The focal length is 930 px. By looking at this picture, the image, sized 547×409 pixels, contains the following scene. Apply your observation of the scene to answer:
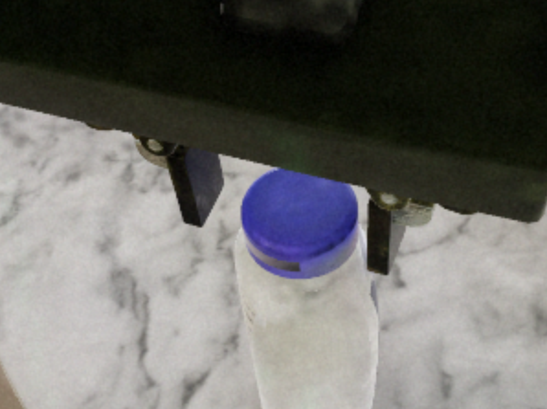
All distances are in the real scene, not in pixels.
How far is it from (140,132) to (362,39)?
4.0 centimetres

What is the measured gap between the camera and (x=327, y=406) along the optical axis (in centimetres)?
36.2

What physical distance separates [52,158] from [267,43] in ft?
1.376

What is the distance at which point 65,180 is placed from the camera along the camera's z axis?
50.9 centimetres

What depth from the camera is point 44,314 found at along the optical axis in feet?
1.503

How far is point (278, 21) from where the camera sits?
0.117 meters

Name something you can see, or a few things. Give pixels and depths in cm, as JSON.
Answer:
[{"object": "white bottle", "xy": [314, 400], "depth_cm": 35.7}]

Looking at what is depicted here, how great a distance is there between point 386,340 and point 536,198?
1.069 ft

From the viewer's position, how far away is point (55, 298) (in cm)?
46.3

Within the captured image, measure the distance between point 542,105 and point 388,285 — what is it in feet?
1.145

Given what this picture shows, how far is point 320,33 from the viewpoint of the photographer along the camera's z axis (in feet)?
0.379

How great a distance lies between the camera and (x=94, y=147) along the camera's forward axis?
0.522 metres

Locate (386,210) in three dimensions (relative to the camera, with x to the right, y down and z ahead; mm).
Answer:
(33, 2, 275)

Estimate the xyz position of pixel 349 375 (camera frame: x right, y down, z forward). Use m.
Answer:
(0.028, 0.064, 0.345)

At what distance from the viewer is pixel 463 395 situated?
41.5 centimetres
